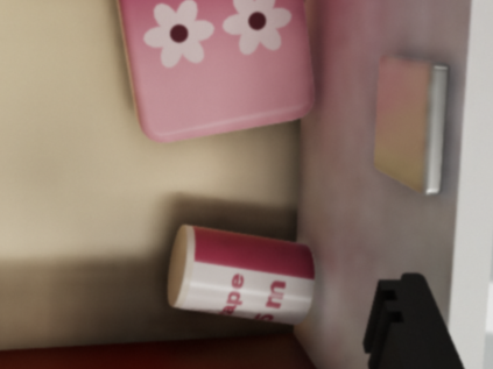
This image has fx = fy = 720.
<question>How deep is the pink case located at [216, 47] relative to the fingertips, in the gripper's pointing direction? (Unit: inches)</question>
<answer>8.3 inches</answer>
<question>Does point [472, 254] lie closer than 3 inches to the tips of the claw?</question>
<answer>nope</answer>
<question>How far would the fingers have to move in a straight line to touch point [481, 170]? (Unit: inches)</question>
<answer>5.7 inches</answer>
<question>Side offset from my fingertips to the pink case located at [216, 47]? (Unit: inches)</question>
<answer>right 1.1 inches</answer>
